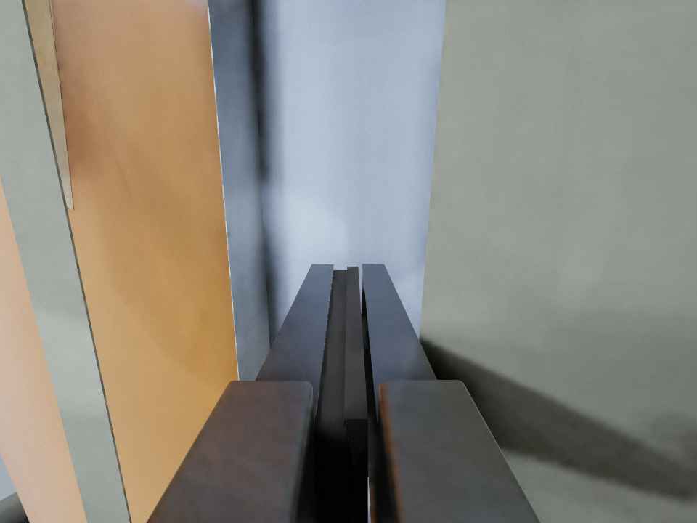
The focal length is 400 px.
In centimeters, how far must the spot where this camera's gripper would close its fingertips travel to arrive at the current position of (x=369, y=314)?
2.2

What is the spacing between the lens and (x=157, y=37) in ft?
0.440

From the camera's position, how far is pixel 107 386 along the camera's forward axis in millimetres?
263

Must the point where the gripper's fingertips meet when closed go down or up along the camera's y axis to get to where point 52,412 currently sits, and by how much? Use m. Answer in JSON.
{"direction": "down", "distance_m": 0.144}

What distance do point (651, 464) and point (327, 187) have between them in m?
0.078

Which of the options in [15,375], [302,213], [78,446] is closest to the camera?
[78,446]

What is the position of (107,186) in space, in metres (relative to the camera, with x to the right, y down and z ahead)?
(-0.113, -0.035, 0.188)

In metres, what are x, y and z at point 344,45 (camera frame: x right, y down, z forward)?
(-0.001, -0.047, 0.087)

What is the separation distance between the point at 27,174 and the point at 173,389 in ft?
0.524

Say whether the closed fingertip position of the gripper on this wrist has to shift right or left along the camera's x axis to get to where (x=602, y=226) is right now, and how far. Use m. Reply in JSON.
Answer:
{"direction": "right", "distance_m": 0.025}

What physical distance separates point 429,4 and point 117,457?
10.2 centimetres

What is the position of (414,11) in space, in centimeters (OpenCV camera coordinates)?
(1.2, -4.7, 7.5)

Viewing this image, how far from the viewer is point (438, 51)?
0.243 ft

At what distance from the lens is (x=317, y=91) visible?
0.309 ft

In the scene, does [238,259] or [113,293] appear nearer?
[238,259]

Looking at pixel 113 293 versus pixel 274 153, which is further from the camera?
pixel 113 293

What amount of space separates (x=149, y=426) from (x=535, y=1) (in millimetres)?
261

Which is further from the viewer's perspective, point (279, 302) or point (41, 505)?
point (41, 505)

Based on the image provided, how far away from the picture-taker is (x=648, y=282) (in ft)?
0.128

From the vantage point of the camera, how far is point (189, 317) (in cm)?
16.7

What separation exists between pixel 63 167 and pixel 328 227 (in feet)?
0.618

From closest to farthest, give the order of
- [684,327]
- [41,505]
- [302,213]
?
[684,327] < [302,213] < [41,505]

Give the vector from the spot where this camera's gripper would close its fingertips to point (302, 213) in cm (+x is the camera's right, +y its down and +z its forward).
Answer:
(-1.2, -2.1, 3.1)

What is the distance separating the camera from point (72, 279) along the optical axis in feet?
0.209

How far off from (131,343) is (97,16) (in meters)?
0.154

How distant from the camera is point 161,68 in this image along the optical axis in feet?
0.449

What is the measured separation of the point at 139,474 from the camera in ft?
0.868
